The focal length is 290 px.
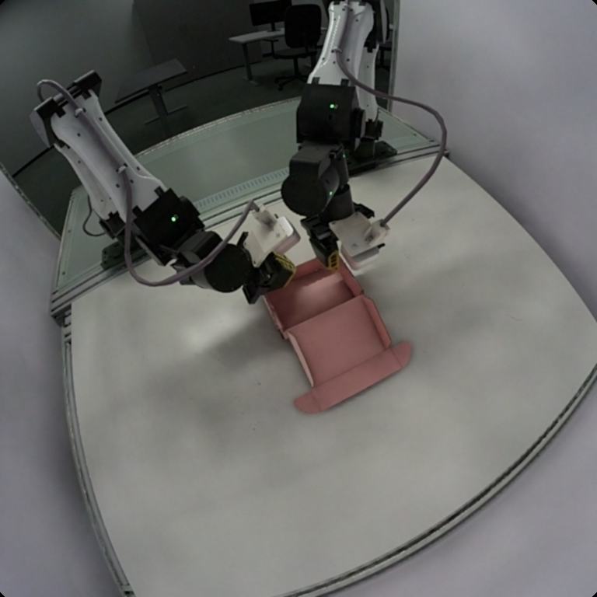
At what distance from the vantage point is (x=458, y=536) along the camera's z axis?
28.2 cm

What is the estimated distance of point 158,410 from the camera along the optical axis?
0.430 metres

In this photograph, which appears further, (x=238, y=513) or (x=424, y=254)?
(x=424, y=254)

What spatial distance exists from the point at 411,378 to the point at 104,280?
702 millimetres

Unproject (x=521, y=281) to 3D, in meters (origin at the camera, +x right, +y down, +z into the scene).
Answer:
(0.481, -0.038, 0.493)

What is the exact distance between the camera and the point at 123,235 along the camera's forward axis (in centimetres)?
53.5

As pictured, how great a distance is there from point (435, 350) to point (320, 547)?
0.365 m

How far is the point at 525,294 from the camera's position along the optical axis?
0.477 metres

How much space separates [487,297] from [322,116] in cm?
44.3

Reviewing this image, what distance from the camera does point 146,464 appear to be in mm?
381

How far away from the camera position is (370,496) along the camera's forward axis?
0.342 metres

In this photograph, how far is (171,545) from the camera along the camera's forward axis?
0.309m

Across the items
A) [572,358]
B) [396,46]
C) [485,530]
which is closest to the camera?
[485,530]

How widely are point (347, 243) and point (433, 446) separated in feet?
1.085

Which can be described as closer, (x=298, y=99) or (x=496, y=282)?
(x=496, y=282)

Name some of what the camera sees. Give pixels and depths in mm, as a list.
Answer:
- pink cardboard box (322,333): 447 mm

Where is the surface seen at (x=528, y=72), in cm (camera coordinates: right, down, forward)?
(51.7, -50.6, 35.2)

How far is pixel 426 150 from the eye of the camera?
742 millimetres
